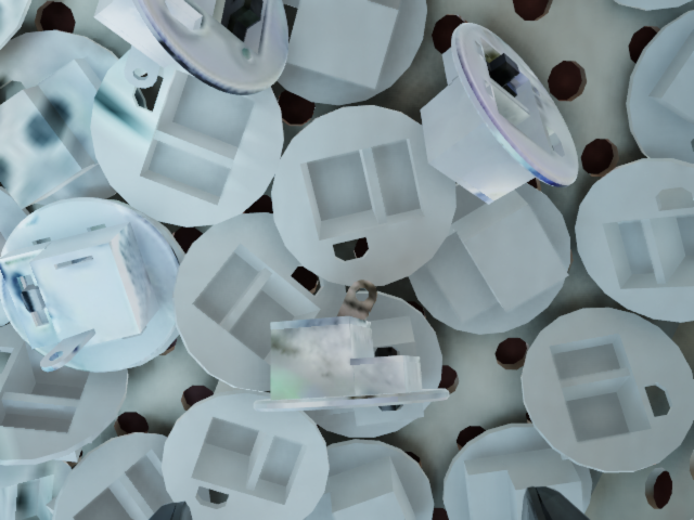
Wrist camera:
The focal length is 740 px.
Query: Out of the spot at (617,449) and the spot at (532,497), which is closer in?
Result: the spot at (532,497)
Query: Of the two, the spot at (151,368) and the spot at (690,57), which one is farther back?
Result: the spot at (151,368)
Query: What's the camera depth reading for the spot at (235,113)?
Result: 142 mm
